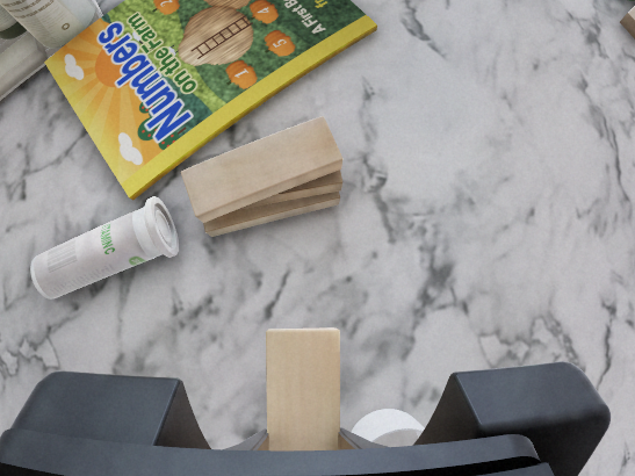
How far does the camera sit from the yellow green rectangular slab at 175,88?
25.2 cm
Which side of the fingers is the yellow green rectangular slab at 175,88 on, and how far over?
left: 7.6 cm
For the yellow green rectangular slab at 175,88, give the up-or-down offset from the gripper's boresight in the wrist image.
up: 10.7 cm
